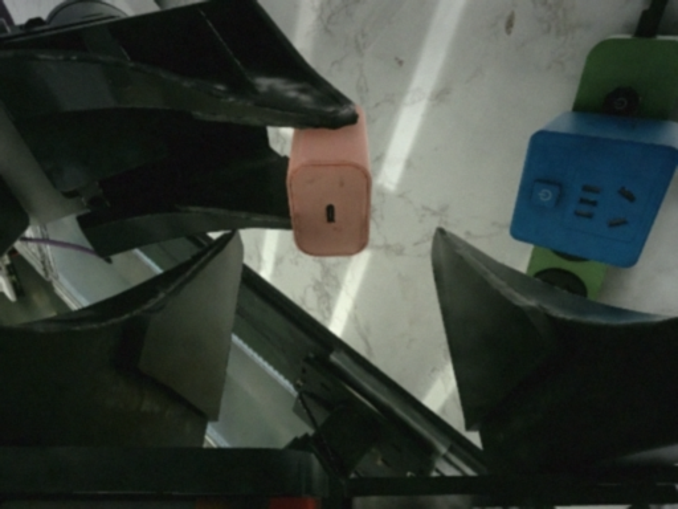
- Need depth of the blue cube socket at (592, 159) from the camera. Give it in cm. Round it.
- 19 cm
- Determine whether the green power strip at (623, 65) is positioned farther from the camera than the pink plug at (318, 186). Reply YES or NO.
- YES
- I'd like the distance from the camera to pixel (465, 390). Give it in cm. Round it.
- 12 cm
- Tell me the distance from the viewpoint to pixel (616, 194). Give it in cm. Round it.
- 19 cm
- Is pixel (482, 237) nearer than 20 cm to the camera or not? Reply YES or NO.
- NO
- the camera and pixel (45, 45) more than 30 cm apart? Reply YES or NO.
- NO
